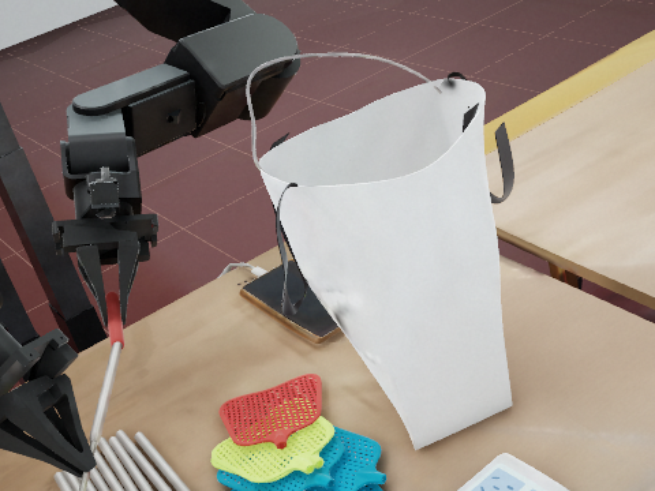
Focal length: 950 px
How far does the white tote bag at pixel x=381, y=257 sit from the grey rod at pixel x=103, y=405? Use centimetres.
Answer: roughly 27.2 centimeters
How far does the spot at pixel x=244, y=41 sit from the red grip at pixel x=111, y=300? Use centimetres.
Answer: roughly 37.5 centimeters
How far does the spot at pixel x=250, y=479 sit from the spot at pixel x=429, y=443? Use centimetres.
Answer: roughly 16.3 centimeters
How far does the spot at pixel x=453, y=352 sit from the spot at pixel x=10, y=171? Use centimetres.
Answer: roughly 82.7 centimeters
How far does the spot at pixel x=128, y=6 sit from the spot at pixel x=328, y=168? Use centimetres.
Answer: roughly 45.4 centimeters
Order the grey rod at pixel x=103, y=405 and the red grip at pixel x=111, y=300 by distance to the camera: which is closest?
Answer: the grey rod
